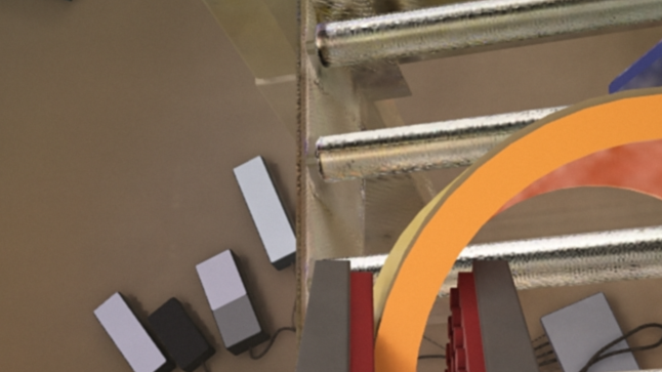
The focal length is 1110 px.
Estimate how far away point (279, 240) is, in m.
1.319
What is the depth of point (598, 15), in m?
0.574
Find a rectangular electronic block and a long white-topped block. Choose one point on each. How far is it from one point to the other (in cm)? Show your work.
Rectangular electronic block: at (229, 278), depth ≈ 131.5 cm
Long white-topped block: at (257, 180), depth ≈ 135.4 cm
Difference in the image plane ≈ 12.2 cm
Depth difference = 135.4 - 131.5 = 3.9 cm
Distance = √(difference in the image plane² + depth difference²) = √(12.2² + 3.9²) = 12.8 cm
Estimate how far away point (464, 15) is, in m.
0.588
